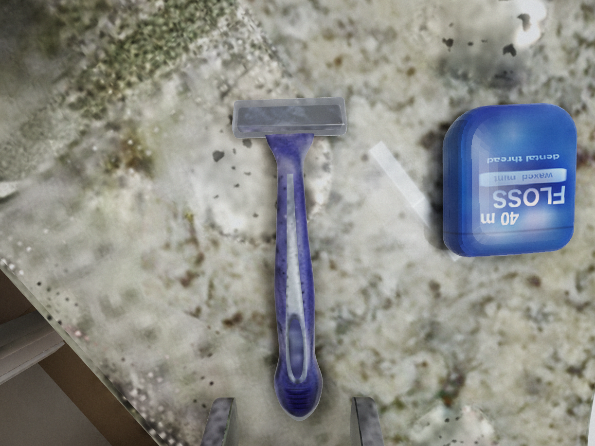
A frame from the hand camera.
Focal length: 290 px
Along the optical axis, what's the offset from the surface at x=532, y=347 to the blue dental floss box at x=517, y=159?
Approximately -0.9 inches.
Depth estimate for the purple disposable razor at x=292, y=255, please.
Approximately 3.7 inches.
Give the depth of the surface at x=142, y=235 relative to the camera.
Approximately 4.6 inches.
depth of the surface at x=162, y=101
Approximately 4.5 inches.
